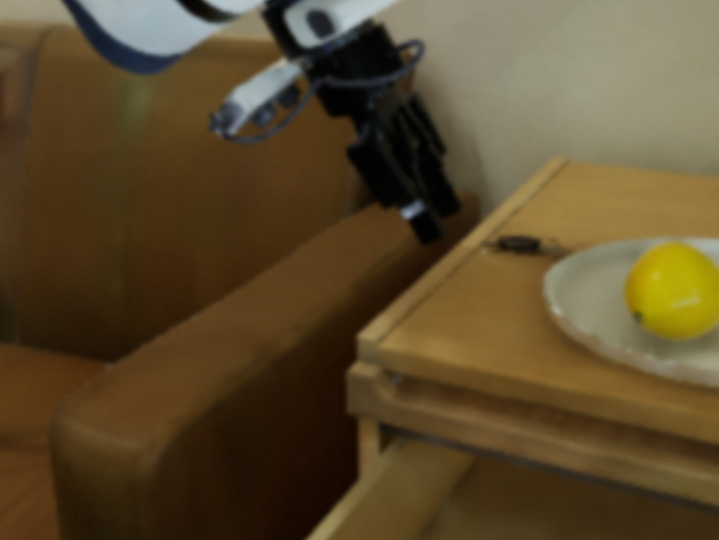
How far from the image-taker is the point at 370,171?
0.83 meters

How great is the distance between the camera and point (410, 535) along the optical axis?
36.25 inches

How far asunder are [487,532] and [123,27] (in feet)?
1.69

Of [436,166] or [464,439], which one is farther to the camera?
[436,166]

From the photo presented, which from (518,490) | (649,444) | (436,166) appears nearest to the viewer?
(649,444)

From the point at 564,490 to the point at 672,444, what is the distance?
0.23m

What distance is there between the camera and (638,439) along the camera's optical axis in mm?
796

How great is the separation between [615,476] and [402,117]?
30.8cm

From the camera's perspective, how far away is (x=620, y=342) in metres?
0.84

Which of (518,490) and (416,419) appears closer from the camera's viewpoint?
(416,419)

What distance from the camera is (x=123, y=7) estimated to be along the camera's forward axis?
2.535ft

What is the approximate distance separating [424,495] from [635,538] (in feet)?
0.57

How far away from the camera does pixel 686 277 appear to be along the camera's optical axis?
813 mm

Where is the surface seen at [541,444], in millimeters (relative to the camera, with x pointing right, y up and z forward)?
(126, -122, 792)

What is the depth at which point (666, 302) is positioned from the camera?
0.81 meters

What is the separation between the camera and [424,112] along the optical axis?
926mm

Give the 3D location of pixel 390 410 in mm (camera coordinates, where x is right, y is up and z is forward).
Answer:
(23, -106, 838)
